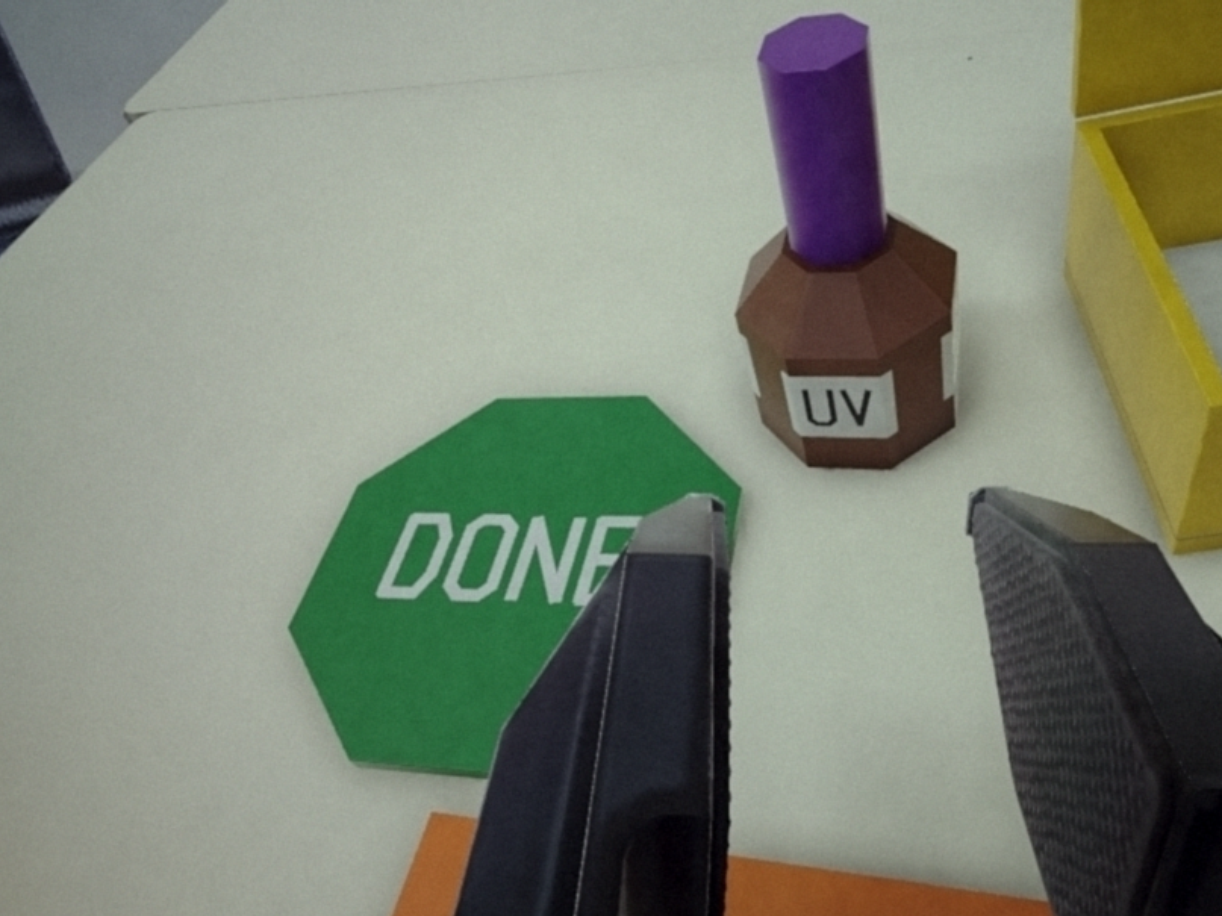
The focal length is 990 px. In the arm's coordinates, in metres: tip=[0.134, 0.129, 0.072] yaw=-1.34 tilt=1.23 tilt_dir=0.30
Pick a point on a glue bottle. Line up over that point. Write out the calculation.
Glue bottle: at (804, 344)
Going straight down, the gripper lands at: (915, 803)
Offset right in the picture ≈ -0.014 m
Offset up in the picture ≈ 0.077 m
Picture right, in the arm's axes = (cos(yaw), sin(yaw)) = (cos(-1.34), sin(-1.34)) = (0.229, -0.973)
Picture up, in the arm's axes = (-sin(yaw), cos(yaw)) = (0.973, 0.229)
Move = offset right × picture right + offset up × picture up = -0.014 × (0.229, -0.973) + 0.077 × (0.973, 0.229) = (0.072, 0.031) m
New position = tip + move = (0.134, 0.129) + (0.072, 0.031) = (0.206, 0.160) m
Length of the move = √(0.072² + 0.031²) = 0.078 m
Lined up already (within 0.02 m)? 0.078 ≥ 0.02, so no
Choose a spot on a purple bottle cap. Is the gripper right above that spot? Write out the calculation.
Purple bottle cap: at (830, 67)
Going straight down, the gripper lands at: (915, 803)
Offset right in the picture ≈ -0.002 m
Offset up in the picture ≈ 0.087 m
Picture right, in the arm's axes = (cos(yaw), sin(yaw)) = (cos(-1.34), sin(-1.34)) = (0.229, -0.973)
Picture up, in the arm's axes = (-sin(yaw), cos(yaw)) = (0.973, 0.229)
Move = offset right × picture right + offset up × picture up = -0.002 × (0.229, -0.973) + 0.087 × (0.973, 0.229) = (0.084, 0.022) m
New position = tip + move = (0.134, 0.129) + (0.084, 0.022) = (0.218, 0.151) m
Length of the move = √(0.084² + 0.022²) = 0.087 m
Lined up (within 0.02 m)? 0.087 ≥ 0.02, so no
